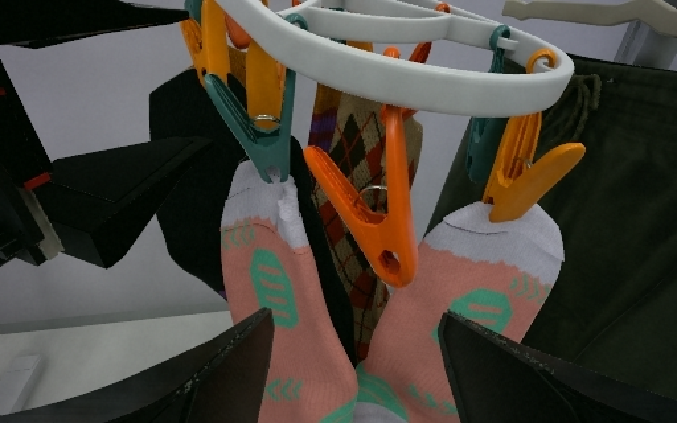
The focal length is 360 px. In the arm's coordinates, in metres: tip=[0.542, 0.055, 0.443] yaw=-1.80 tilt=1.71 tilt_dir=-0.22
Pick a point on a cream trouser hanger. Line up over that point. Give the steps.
Cream trouser hanger: at (643, 12)
Spot straight below the gripper: below the image
Error right in the image ≈ 0.193 m
Error up in the image ≈ 0.191 m
Image right, in the arm's axes = (cos(yaw), sin(yaw)) = (cos(-1.80), sin(-1.80)) = (-0.227, -0.974)
Image up, in the arm's axes = (-sin(yaw), cos(yaw)) = (0.974, -0.227)
Move = error right · image right + error up · image up = 0.193 · (-0.227, -0.974) + 0.191 · (0.974, -0.227) = (0.142, -0.231) m
Target = tip + move = (0.542, 0.055) + (0.142, -0.231) = (0.684, -0.176) m
Length of the move = √(0.142² + (-0.231)²) = 0.271 m
Lined up already (within 0.02 m)? 0.271 ≥ 0.02, so no
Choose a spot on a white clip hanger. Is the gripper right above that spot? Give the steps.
White clip hanger: at (265, 136)
Spot straight below the gripper: below the image
Error right in the image ≈ -0.041 m
Error up in the image ≈ 0.077 m
Image right, in the arm's axes = (cos(yaw), sin(yaw)) = (cos(-1.80), sin(-1.80)) = (-0.227, -0.974)
Image up, in the arm's axes = (-sin(yaw), cos(yaw)) = (0.974, -0.227)
Move = error right · image right + error up · image up = -0.041 · (-0.227, -0.974) + 0.077 · (0.974, -0.227) = (0.084, 0.022) m
Target = tip + move = (0.542, 0.055) + (0.084, 0.022) = (0.626, 0.077) m
Length of the move = √(0.084² + 0.022²) = 0.087 m
Lined up (within 0.02 m)? 0.087 ≥ 0.02, so no
